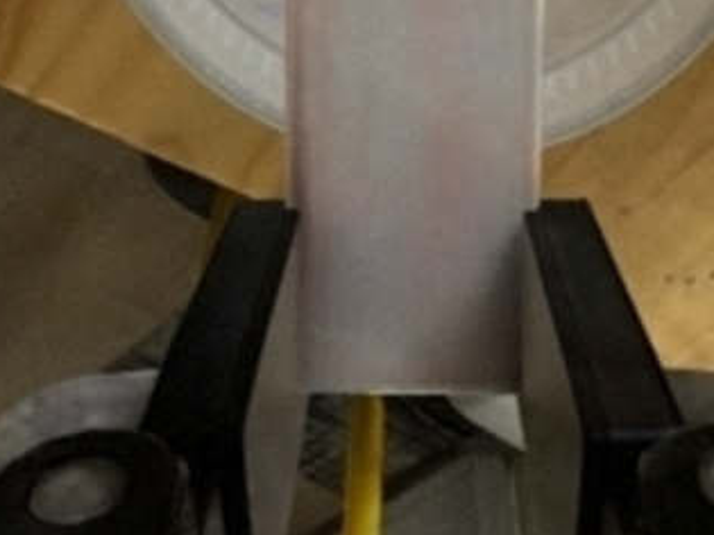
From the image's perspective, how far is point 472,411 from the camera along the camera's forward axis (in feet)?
3.821

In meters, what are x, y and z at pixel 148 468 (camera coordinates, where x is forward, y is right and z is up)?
(0.052, -0.012, -0.011)

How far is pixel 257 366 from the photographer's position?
0.065 metres

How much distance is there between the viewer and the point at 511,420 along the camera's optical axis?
116.8 cm

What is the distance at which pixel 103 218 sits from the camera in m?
1.713

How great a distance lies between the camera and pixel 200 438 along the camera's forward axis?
0.194ft

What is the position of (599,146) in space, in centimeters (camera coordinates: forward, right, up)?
(34.6, 9.6, 4.9)

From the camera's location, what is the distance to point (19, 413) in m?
0.066

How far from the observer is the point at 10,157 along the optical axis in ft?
5.280

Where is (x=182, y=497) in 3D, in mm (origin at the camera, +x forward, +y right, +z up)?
(51, -9, -12)

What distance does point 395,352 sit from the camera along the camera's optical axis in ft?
0.292

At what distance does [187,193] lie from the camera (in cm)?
161.2
